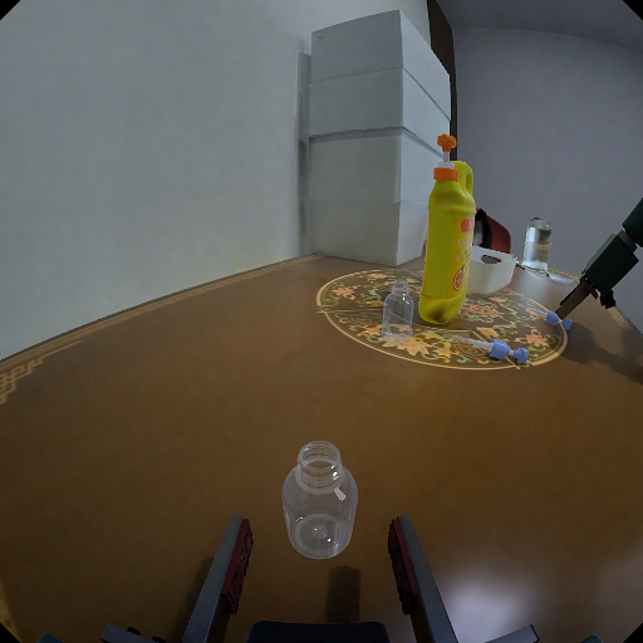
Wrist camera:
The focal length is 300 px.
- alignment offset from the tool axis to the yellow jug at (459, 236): right 175 mm, up 158 mm
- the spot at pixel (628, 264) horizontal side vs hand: right
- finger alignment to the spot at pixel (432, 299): right 148 mm, up 75 mm
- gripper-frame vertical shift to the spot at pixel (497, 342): up 34 mm
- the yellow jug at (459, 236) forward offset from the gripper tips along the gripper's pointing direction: 269 mm
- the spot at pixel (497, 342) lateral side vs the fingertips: right
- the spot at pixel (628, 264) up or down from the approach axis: up
